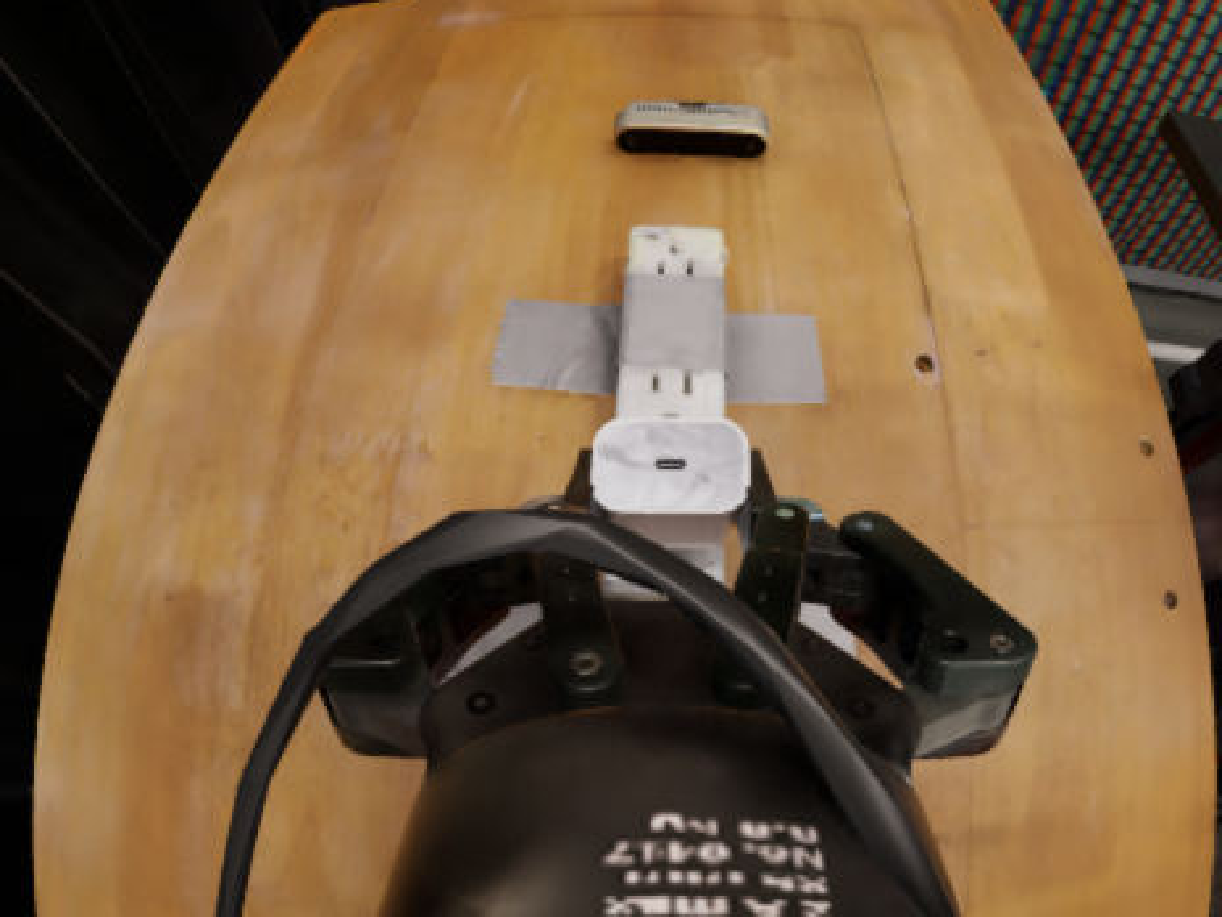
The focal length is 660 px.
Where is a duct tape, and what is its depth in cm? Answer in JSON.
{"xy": [609, 335], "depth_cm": 29.6}
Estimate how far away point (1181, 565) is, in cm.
25.1
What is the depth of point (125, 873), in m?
0.18
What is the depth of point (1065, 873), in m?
0.19
